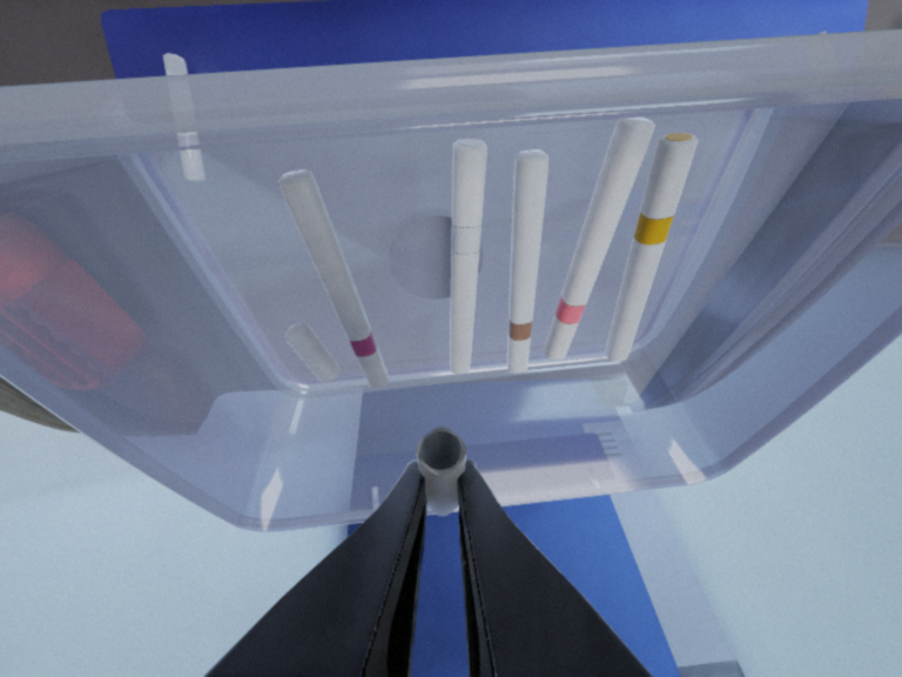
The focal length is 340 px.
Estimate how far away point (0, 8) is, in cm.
10.6
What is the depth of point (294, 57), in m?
0.066
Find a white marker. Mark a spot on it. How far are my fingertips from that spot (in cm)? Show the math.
Where the fingertips would meet: at (442, 474), depth ≈ 11.3 cm
White marker: at (462, 313), depth ≈ 17.2 cm
Ahead = object depth - fingertip depth = 17.2 - 11.3 = 5.9 cm
Right of the fingertips ≈ 0.8 cm
Down from the fingertips ≈ -5.8 cm
Straight-line distance = √(ahead² + right² + down²) = √(5.9² + 0.8² + (-5.8)²) = 8.3 cm
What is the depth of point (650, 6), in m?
0.068
